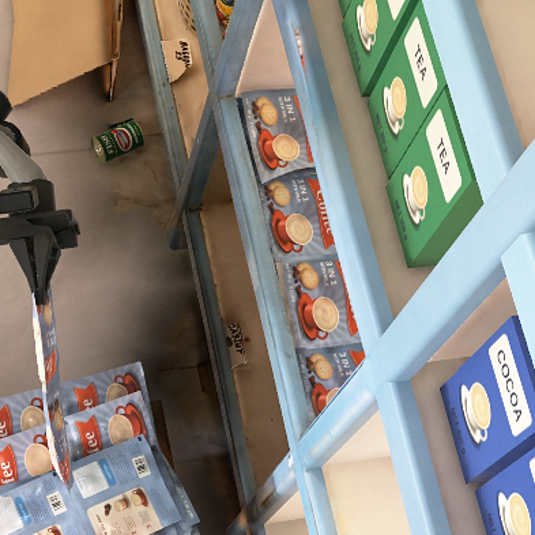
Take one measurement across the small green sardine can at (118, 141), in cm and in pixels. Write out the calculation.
True size ≈ 9.9 cm
Endpoints: (94, 152), (142, 131)
Size in pixels = √((142 - 94)² + (152 - 131)²) = 52 px
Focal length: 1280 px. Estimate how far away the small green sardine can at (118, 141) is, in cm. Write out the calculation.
Distance = focal length × true size / size in pixels = 1280 × 9.9 / 52 = 243.7 cm
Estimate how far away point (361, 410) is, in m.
1.389
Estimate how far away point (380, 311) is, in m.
1.322
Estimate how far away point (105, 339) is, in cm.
222.5
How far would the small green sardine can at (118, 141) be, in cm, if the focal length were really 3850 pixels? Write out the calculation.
Distance = focal length × true size / size in pixels = 3850 × 9.9 / 52 = 733.0 cm
